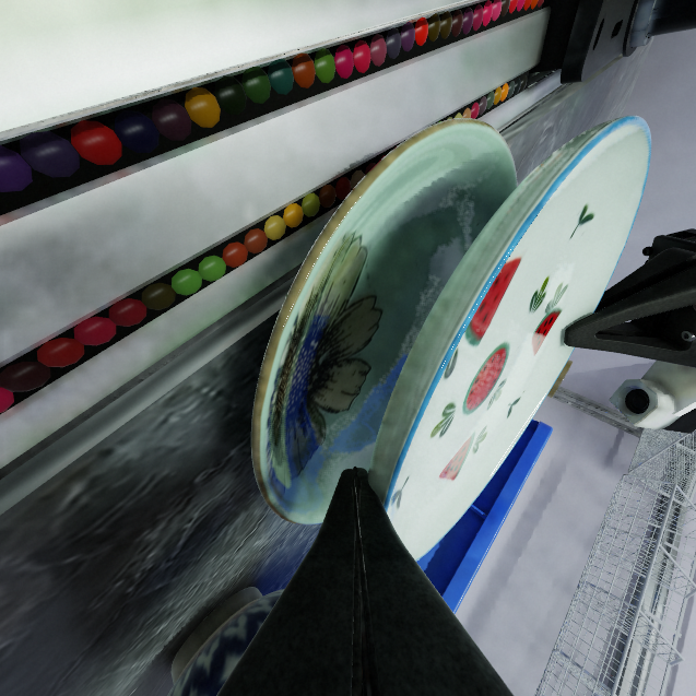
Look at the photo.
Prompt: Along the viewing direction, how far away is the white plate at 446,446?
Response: It's 140 millimetres away.

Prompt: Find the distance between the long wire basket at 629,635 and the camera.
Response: It's 384 millimetres away.

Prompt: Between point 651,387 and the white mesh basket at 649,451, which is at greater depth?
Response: I'd go with the white mesh basket at 649,451.

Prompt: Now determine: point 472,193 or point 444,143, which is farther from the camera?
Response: That's point 472,193.

